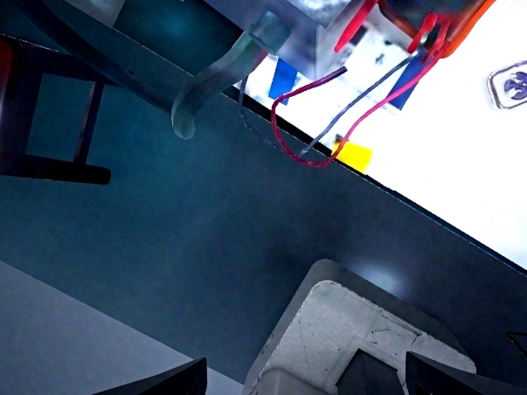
Question: Move the end effector until it points at the white case at (519,85) — how far in each direction, sideways and vertical?
Answer: Move 19.4 cm right and 16.2 cm up to align with the white case at (519,85).

Question: Point (328,162) sideways from the fingers: how far?
Answer: About 1.7 cm right, I think.

Question: How far forward until the jaws are level with the white case at (519,85)?
Answer: 17.9 cm more.

Question: Find the left/right offset of point (317,45) relative to the tips of the gripper.
Answer: 0.6 cm right.

Question: Would the hand remain short of point (328,162) following a 7.4 cm forward move along its axis? Write 1 for yes and 0 for no.
Answer: 1

